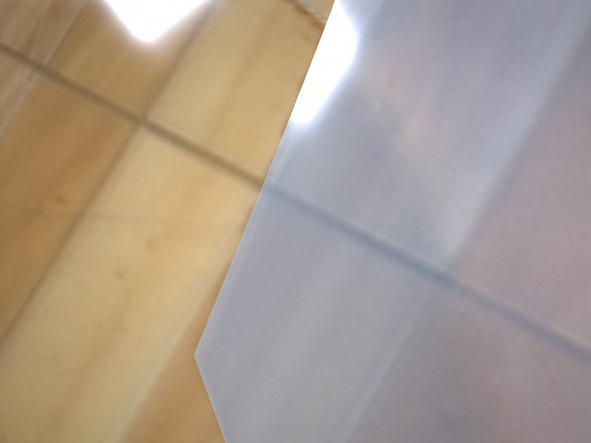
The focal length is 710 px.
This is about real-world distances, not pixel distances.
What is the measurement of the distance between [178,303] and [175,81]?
8.6 centimetres

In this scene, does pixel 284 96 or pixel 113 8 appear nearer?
pixel 284 96

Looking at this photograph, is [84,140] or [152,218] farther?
[84,140]

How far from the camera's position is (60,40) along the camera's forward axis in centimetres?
30.0

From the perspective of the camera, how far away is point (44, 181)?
0.28 m

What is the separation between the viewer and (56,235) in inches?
10.50

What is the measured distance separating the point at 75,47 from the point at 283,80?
0.10 m

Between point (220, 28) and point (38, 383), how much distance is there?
0.473 feet

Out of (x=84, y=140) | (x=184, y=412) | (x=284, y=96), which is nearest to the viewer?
(x=184, y=412)

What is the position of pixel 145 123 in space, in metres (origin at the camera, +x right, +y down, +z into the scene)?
(-0.056, -0.037, 0.266)

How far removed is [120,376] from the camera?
0.24 meters

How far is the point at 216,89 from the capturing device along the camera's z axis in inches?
10.12

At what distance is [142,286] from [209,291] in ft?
0.09

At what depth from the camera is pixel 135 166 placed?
0.26m

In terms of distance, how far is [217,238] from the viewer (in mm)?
237

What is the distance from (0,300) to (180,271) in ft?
0.26

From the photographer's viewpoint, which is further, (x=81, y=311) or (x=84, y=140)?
(x=84, y=140)

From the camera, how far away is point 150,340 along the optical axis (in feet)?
0.77

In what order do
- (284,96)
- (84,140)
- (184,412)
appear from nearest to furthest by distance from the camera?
(184,412) → (284,96) → (84,140)

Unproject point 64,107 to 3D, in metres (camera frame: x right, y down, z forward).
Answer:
(-0.093, -0.046, 0.287)

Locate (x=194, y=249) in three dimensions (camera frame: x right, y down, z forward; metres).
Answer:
(-0.034, 0.009, 0.239)

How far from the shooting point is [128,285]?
0.807 feet

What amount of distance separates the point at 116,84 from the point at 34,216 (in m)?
0.06
